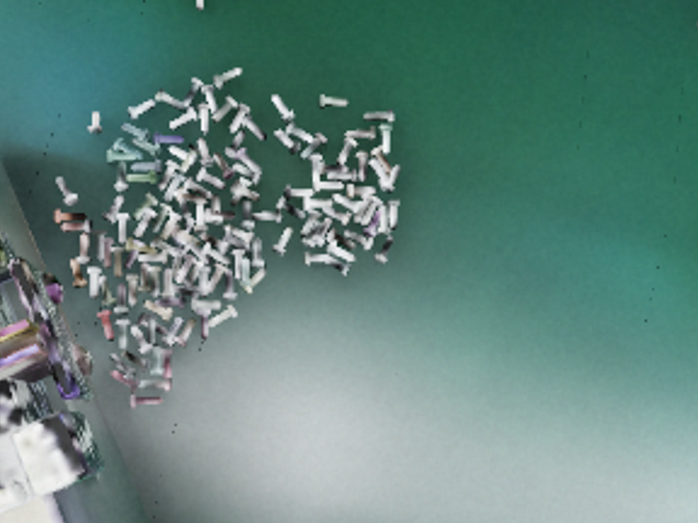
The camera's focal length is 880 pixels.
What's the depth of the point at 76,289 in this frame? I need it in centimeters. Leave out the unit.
20.1

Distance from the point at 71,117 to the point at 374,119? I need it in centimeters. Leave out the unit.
7.3

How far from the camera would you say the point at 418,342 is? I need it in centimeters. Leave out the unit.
20.9

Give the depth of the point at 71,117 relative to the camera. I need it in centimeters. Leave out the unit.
20.9

